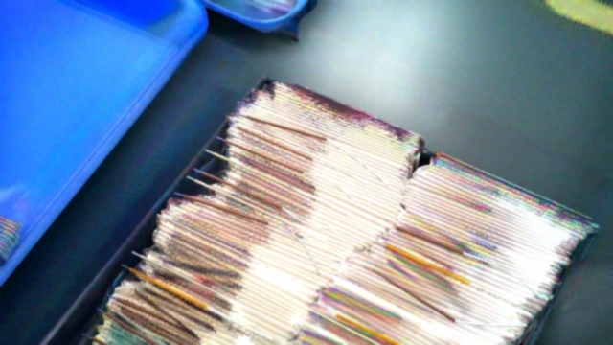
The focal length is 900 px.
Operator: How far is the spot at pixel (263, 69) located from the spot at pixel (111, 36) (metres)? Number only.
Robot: 0.104
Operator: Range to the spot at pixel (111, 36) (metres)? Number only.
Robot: 0.586
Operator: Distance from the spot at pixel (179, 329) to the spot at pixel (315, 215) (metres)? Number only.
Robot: 0.092
